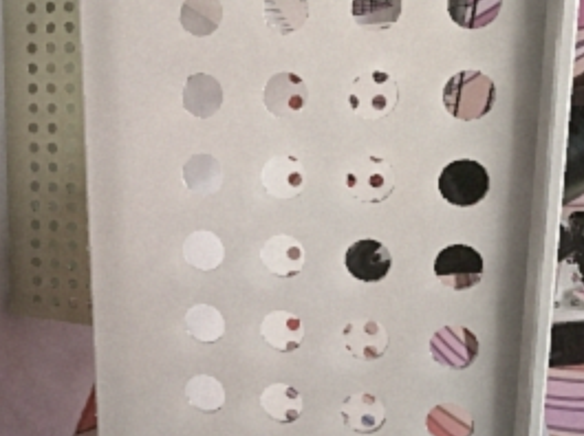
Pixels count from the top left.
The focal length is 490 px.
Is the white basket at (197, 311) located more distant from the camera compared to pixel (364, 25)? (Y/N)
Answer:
N
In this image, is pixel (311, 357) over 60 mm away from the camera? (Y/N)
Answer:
Y
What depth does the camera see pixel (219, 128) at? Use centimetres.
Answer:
Pixel (219, 128) sits about 8.9 cm away.
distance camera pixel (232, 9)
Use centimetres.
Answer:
Its depth is about 8.4 cm.
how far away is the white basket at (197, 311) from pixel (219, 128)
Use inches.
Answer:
About 4.0 in.
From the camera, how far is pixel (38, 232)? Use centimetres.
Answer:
36.9 cm or so.
